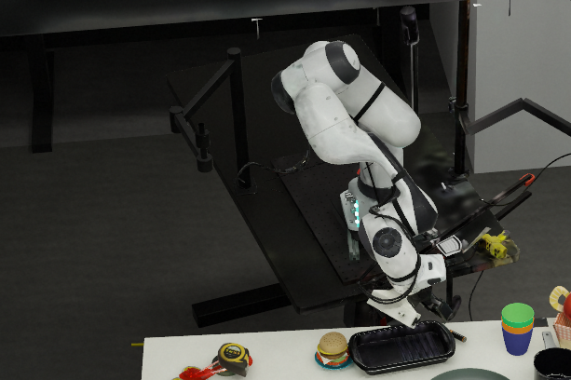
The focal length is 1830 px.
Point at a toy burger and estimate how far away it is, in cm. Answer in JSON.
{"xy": [333, 346], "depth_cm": 437.7}
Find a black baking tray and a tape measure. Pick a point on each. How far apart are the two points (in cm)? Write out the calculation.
Black baking tray: at (379, 350), depth: about 445.9 cm
Tape measure: at (234, 353), depth: about 435.9 cm
Gap across the image: about 34.5 cm
Depth gap = 445.9 - 435.9 = 10.0 cm
Total distance = sqrt(gap across the image^2 + depth gap^2) = sqrt(34.5^2 + 10.0^2) = 35.9 cm
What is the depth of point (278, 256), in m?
4.701
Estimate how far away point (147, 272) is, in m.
5.983
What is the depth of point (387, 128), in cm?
442.1
